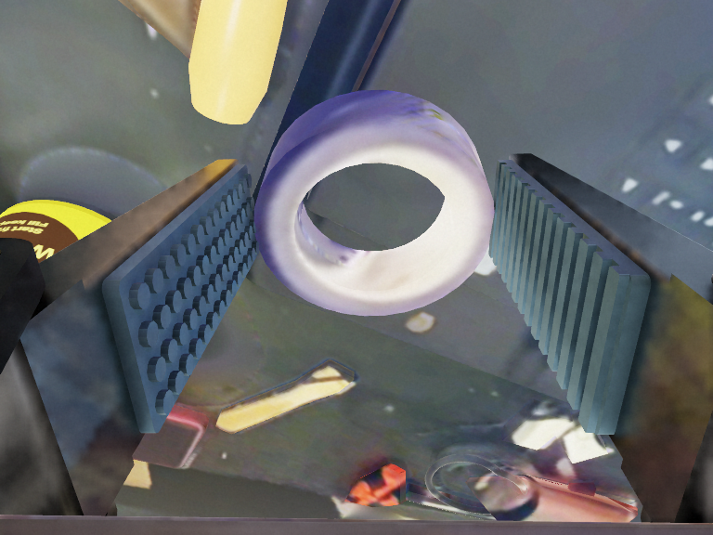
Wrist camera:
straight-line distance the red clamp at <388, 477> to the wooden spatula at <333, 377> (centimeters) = 11.7
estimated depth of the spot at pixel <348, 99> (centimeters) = 10.5
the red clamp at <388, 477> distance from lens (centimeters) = 35.9
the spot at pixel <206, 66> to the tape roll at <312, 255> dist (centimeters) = 7.5
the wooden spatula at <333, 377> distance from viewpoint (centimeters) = 29.2
